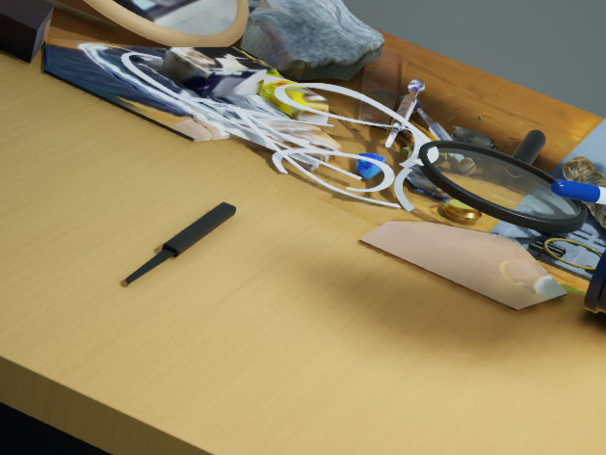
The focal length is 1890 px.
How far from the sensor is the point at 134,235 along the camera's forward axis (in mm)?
881

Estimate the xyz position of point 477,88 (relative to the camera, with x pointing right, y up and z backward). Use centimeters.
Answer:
(11.3, 9.0, -122.0)

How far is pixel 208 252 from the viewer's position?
887mm

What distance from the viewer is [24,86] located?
1.015 m

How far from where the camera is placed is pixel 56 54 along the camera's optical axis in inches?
41.84

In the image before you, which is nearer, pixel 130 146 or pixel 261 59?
pixel 130 146

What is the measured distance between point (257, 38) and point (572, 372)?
14.56 inches

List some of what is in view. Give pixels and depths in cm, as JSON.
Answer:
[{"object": "grey angular chunk", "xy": [303, 28], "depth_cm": 117.2}, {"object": "dark red box", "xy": [15, 33], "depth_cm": 104.6}, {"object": "tan card sheet", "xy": [507, 280], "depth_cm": 94.1}, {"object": "black magnifying glass", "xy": [515, 184], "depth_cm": 103.2}]

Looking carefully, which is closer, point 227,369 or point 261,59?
point 227,369

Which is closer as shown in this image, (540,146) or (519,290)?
(519,290)

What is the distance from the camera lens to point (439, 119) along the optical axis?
1146mm

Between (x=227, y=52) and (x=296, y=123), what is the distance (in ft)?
0.225

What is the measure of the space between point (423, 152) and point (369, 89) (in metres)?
0.153

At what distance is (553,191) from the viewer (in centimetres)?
100.8

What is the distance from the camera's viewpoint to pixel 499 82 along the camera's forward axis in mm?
1244

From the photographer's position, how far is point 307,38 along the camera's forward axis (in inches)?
45.52

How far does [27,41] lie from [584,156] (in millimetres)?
344

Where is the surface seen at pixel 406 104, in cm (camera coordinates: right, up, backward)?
(6.0, 7.2, -110.1)
